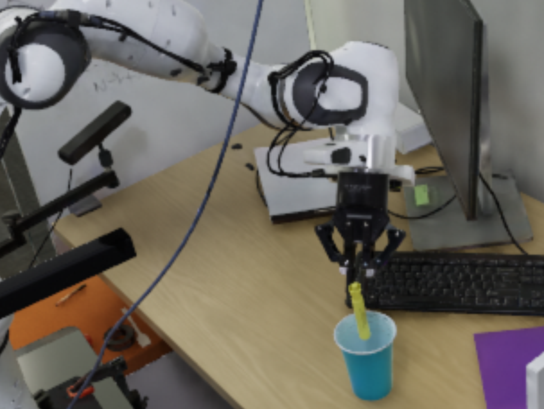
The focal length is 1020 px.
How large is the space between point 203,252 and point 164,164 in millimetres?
383

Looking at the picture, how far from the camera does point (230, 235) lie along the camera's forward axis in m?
2.005

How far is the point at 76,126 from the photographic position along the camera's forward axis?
2.127 m

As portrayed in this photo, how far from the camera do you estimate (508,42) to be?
1.932 m

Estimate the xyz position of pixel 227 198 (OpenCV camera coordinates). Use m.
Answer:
(-0.093, -0.013, 2.120)

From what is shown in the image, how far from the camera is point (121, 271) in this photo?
196.1 centimetres

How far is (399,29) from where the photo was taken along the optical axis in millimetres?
2215

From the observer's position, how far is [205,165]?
2.241 m

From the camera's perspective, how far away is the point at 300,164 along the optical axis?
216.4cm

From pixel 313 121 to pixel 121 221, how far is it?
2.700ft

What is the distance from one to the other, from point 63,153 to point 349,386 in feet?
2.436

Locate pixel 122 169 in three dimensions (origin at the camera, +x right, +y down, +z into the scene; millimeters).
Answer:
(-326, -76, 2235)

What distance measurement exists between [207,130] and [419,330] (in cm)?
83.7

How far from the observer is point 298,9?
2340 mm
